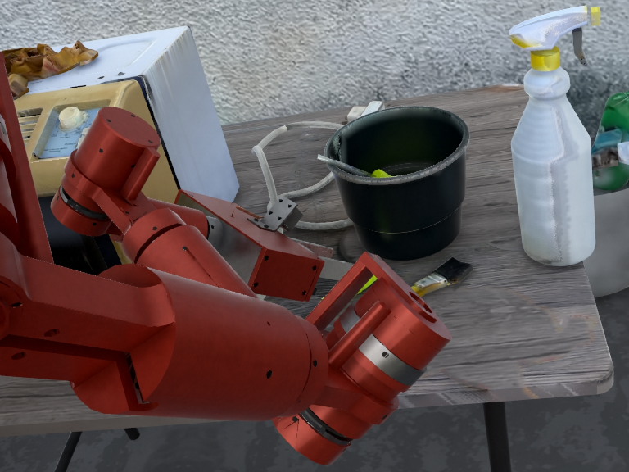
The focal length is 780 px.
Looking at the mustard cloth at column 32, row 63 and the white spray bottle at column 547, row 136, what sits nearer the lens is the white spray bottle.
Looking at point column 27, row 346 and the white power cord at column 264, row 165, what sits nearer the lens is point column 27, row 346.
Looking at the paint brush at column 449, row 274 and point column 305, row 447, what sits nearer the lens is point column 305, row 447.
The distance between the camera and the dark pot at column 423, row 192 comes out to 0.846m.
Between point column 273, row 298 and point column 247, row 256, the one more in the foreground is point column 247, row 256.
